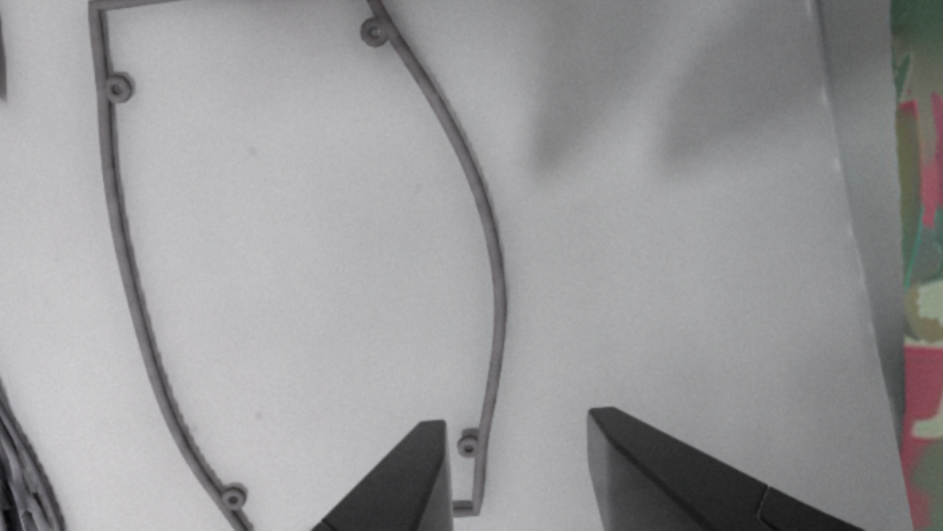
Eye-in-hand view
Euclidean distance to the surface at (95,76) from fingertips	11.6cm
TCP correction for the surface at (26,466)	11.1cm to the left / 3.5cm down
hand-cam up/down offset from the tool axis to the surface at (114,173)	3.5cm up
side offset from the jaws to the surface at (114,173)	8.3cm to the left
